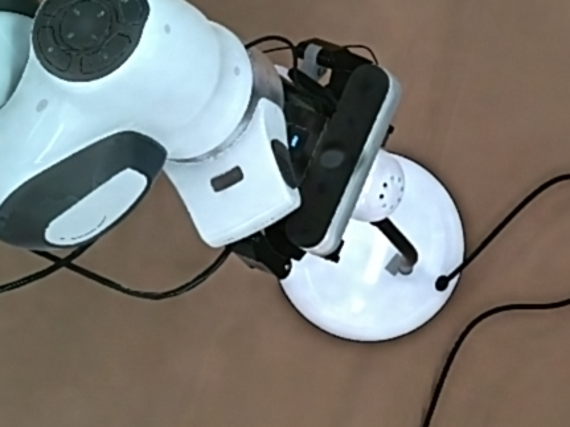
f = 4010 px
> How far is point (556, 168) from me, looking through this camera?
9.8 feet or so.
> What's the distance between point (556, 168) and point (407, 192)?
Approximately 0.4 feet.
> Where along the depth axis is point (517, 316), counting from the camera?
Estimated at 9.8 feet.
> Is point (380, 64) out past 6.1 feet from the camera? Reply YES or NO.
YES
